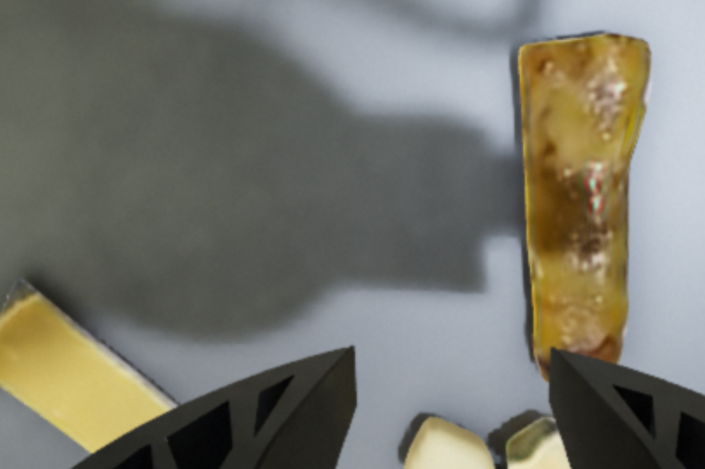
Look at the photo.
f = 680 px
Does the glossy brown slab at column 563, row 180 lie on the left-hand or right-hand side of the gripper?
[a] right [b] left
a
The glossy brown slab - up or down from the gripper axis in the wrist image?
[a] down [b] up
b
How far the fingers are from the yellow dough strip at column 56, row 388?
[a] 39.6 centimeters [b] 6.6 centimeters [c] 21.8 centimeters [d] 12.0 centimeters
d
